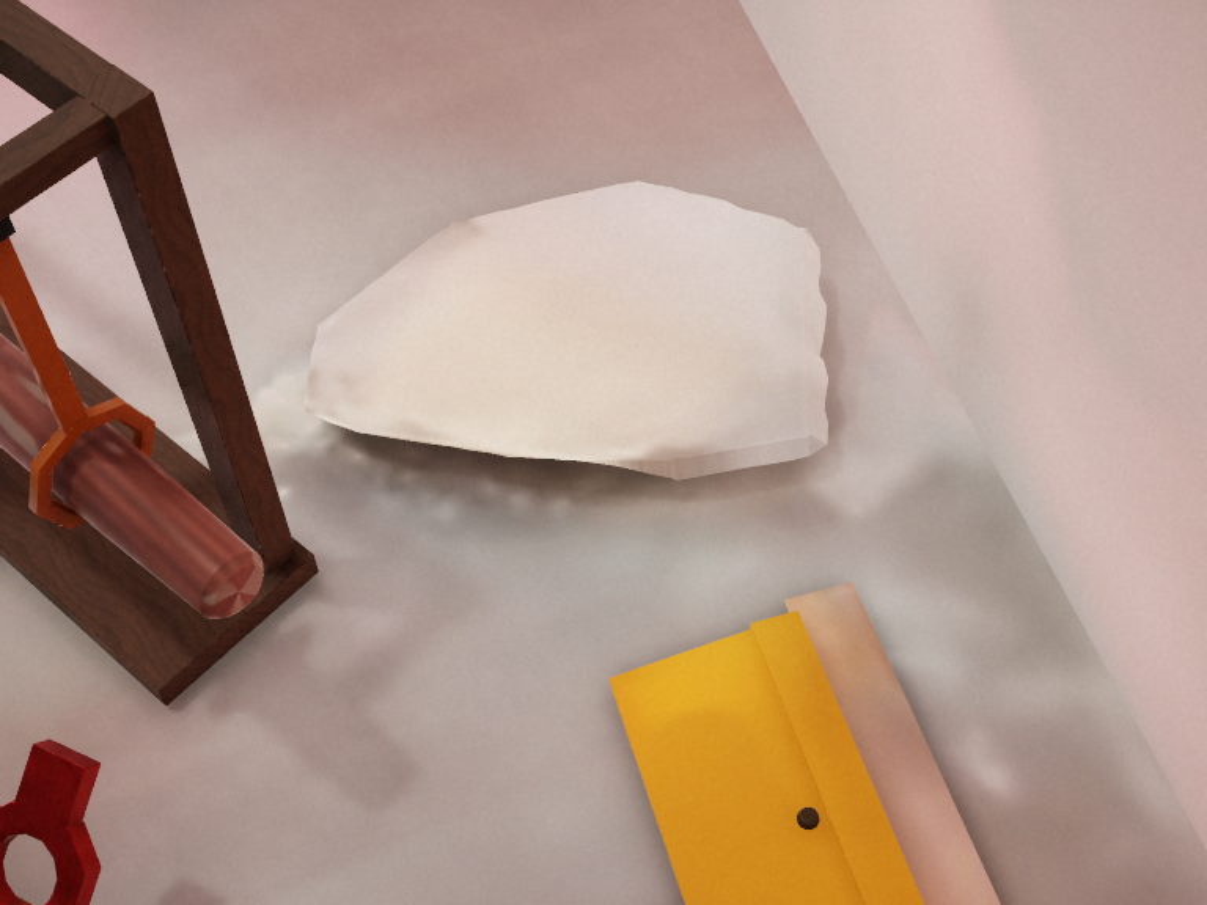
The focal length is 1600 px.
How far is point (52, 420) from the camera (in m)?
0.576
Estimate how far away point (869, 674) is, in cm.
67.8
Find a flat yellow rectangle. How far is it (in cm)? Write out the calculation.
Location: (775, 756)
Edges: (668, 852), (923, 738)
Size in the image = sqrt((923 - 668)^2 + (852 - 738)^2) = 279 px
Actual size ≈ 11.7 cm
Distance = focal length * actual size / size in the image = 1600 * 11.7 / 279 = 67.1 cm
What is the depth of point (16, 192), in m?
0.472
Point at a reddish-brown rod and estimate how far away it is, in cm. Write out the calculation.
Location: (131, 497)
Edges: (132, 558), (187, 491)
Size in the image = sqrt((187 - 132)^2 + (558 - 491)^2) = 87 px
Actual size ≈ 3.0 cm
Distance = focal length * actual size / size in the image = 1600 * 3.0 / 87 = 55.2 cm
